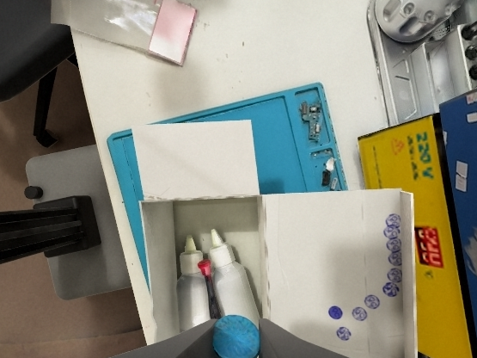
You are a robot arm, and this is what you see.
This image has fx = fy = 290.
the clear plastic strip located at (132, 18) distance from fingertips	33 centimetres
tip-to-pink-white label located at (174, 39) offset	7 centimetres to the left, 19 centimetres up, 23 centimetres forward
